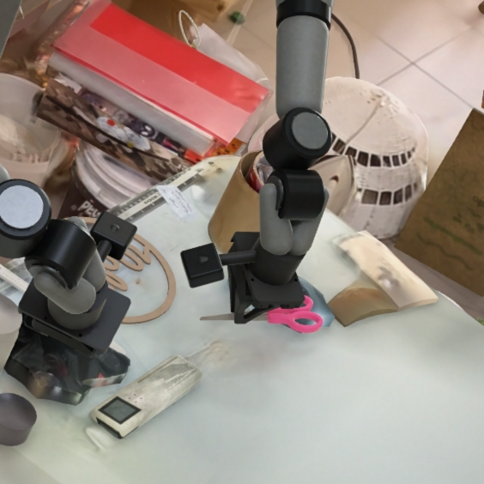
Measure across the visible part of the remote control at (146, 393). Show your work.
True size ≈ 4.8 cm
Endpoints: (136, 379), (159, 412)
Size in the image = √((159 - 136)² + (412 - 379)²) = 40 px
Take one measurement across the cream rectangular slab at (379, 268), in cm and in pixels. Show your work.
True size ≈ 13.9 cm
Endpoints: (344, 235), (419, 305)
Size in the image = √((419 - 344)² + (305 - 235)²) = 103 px
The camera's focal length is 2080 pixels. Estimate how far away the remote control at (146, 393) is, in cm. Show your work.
Distance from the camera = focal length · true size / size in the image = 2080 · 4.8 / 40 = 249.6 cm
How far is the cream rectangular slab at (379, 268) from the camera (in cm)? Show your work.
Distance from the camera = focal length · true size / size in the image = 2080 · 13.9 / 103 = 280.7 cm
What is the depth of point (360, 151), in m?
4.137
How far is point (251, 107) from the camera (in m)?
3.715
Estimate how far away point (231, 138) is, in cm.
361.0
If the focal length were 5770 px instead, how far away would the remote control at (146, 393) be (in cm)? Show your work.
Distance from the camera = focal length · true size / size in the image = 5770 · 4.8 / 40 = 692.4 cm
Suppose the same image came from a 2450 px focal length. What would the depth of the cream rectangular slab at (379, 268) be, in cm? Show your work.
Distance from the camera = focal length · true size / size in the image = 2450 · 13.9 / 103 = 330.6 cm
